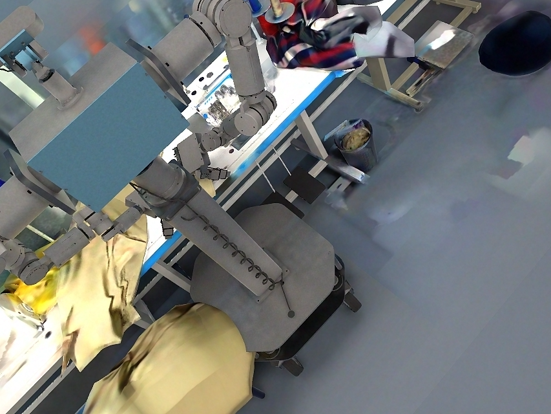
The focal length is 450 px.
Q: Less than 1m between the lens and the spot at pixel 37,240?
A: nope
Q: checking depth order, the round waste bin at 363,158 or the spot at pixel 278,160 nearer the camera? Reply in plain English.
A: The round waste bin at 363,158 is nearer.
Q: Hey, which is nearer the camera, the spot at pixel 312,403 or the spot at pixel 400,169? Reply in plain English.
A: The spot at pixel 312,403 is in front.
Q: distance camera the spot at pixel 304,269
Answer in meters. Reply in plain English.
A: It's about 1.77m away.
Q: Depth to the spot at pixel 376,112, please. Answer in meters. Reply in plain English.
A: Roughly 2.58m.
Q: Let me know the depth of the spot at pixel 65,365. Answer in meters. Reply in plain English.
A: It's about 1.67m away.
